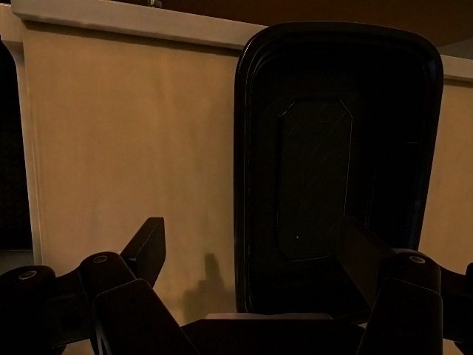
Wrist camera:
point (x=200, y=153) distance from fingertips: 0.083 m.
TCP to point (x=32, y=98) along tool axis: 0.047 m.
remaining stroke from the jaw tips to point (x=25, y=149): 0.073 m.
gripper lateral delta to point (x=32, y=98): 0.137 m left.
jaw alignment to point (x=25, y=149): 0.168 m left, 0.030 m up.
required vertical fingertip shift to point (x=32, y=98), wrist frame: 0.066 m up.
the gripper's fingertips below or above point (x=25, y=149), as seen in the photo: Below.
